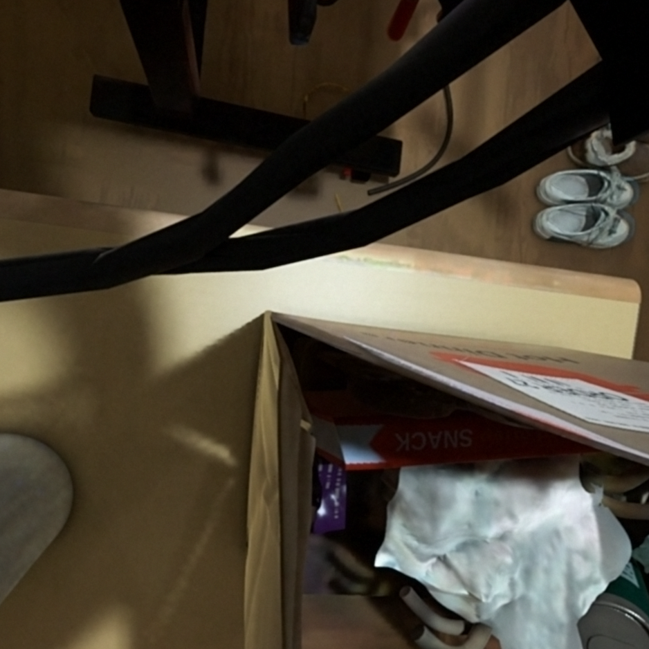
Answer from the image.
<question>Less than 3 feet from the camera: is that where the white shoe at (578, 182) is? (Y/N)</question>
<answer>N.</answer>
<question>What distance is there between the white shoe at (578, 182) and the crumpled napkin at (529, 581)? In feet, please. Roughly is fine.</question>
<answer>4 feet.</answer>
<question>Work out how far the spot at (593, 54) is from the spot at (169, 385). In feet, please. Roughly is fine.</question>
<answer>5 feet.</answer>
